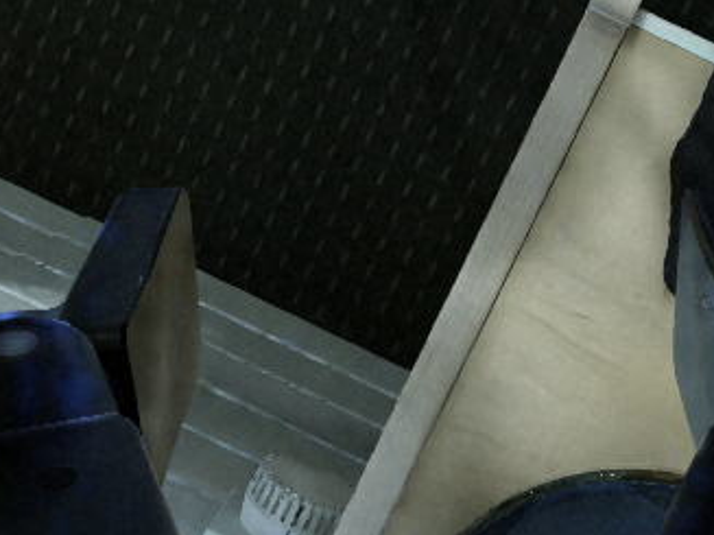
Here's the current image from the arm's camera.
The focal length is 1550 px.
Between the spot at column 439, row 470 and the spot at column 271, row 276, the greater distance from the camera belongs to the spot at column 271, row 276.
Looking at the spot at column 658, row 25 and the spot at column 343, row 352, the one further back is the spot at column 343, row 352.
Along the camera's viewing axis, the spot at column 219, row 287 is 1.213 meters out.
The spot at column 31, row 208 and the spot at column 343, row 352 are 0.263 meters apart.
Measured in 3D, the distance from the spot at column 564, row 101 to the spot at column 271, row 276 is 0.780 meters.
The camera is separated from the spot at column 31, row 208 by 1.202 meters.
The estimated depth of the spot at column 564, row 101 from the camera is 0.643 meters.
